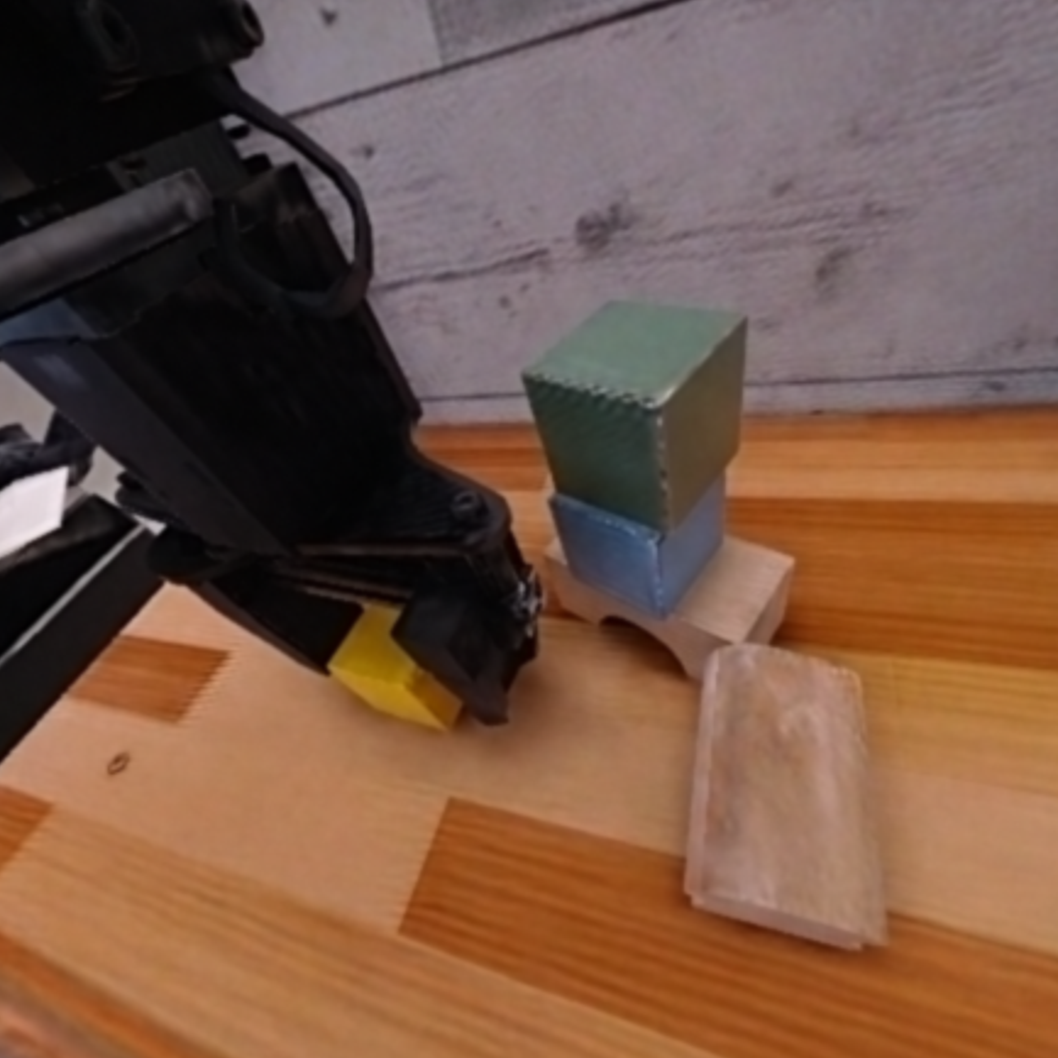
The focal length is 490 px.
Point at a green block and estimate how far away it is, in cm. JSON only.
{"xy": [665, 387], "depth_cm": 7.6}
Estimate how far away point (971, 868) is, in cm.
10.1
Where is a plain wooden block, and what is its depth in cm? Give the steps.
Position in the image: (773, 846)
Edges: (784, 933), (810, 655)
Span in pixels = sqrt((810 - 784)^2 + (933 - 655)^2) = 279 px
Real span: about 5.2 cm
Depth = focal length * real span / span in pixels = 490 * 5.2 / 279 = 9.1 cm
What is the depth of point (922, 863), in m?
0.103
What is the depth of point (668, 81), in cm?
13.6
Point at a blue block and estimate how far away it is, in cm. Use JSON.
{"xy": [665, 565], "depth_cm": 10.4}
